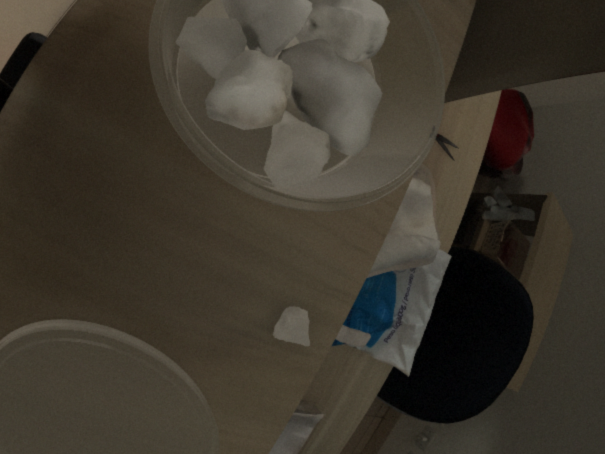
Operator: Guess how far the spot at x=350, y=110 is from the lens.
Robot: 165 mm
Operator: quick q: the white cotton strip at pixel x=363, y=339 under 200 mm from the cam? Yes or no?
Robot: no
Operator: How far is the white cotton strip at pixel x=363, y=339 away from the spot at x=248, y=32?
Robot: 458 mm
